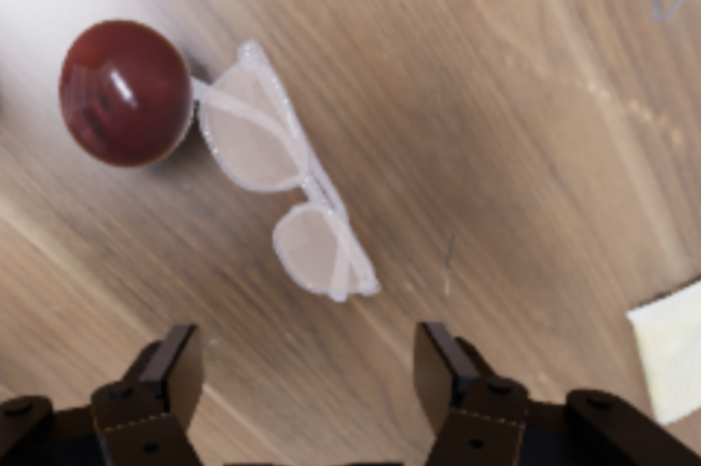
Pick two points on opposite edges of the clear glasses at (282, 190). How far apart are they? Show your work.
Actual size ≈ 13.6 cm
Endpoints: (224, 73), (338, 301)
Size in the image = √((338 − 224)² + (301 − 73)²) = 255 px
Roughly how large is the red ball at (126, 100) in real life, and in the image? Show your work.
Actual size ≈ 5.7 cm
Endpoints: (126, 21), (126, 169)
Size in the image = 169 − 21 = 148 px
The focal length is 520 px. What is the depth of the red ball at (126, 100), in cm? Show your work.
Distance = focal length × actual size / size in the image = 520 × 5.7 / 148 = 20.0 cm
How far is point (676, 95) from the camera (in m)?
0.291
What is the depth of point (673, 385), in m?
0.363
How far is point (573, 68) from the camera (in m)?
0.275
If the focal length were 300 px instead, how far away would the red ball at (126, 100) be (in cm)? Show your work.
Distance = focal length × actual size / size in the image = 300 × 5.7 / 148 = 11.6 cm
